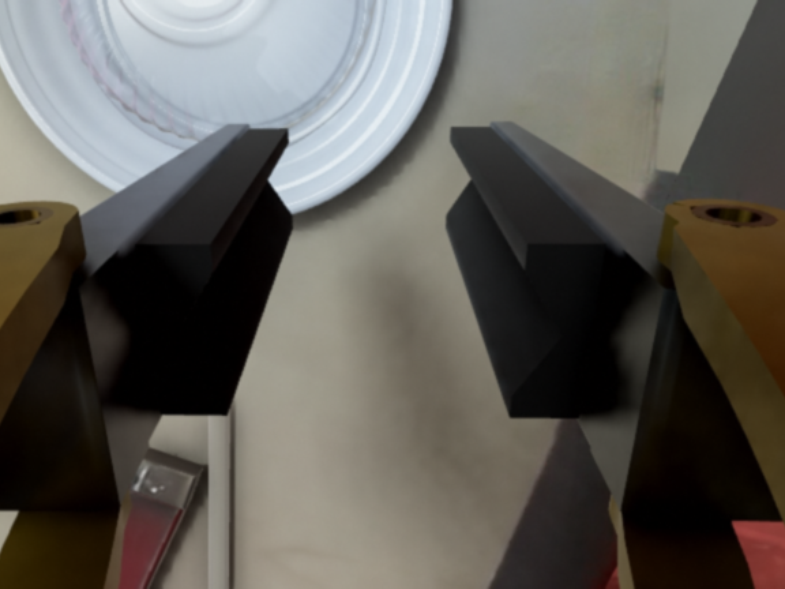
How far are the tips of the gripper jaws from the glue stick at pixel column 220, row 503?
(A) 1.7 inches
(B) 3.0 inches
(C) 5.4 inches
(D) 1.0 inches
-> C
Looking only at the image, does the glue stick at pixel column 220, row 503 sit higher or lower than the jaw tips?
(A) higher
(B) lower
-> B
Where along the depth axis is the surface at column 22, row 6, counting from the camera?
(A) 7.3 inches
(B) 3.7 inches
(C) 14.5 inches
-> A
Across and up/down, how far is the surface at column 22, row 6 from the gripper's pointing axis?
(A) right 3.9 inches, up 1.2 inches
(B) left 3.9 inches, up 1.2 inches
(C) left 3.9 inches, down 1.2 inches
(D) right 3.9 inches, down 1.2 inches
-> B
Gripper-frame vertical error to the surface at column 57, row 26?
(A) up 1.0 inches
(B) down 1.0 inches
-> A
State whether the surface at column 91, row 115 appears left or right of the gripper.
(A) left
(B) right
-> A
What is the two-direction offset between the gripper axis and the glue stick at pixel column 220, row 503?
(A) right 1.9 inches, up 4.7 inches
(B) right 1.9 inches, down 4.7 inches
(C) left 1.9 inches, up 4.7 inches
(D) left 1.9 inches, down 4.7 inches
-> D
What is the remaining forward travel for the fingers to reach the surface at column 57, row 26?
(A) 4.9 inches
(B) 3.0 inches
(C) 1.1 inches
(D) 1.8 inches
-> B
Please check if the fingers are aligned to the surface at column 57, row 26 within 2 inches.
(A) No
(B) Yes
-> A
